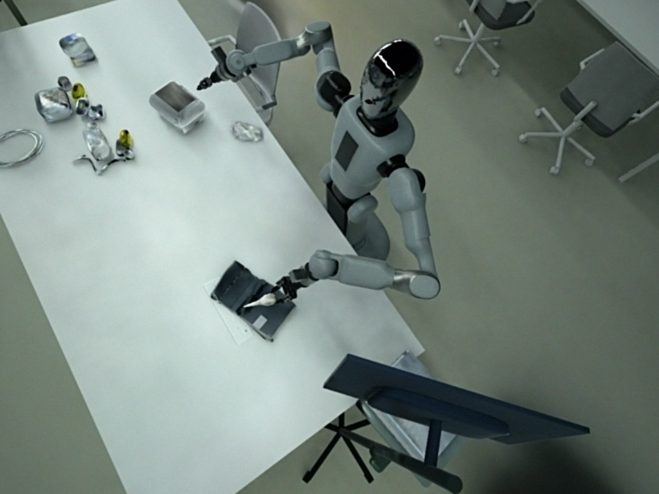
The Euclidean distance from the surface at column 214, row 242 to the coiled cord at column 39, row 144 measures 0.91m.
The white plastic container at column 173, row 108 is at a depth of 1.73m.
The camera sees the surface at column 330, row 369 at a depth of 1.54m.
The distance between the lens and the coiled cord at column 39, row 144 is 1.71m.
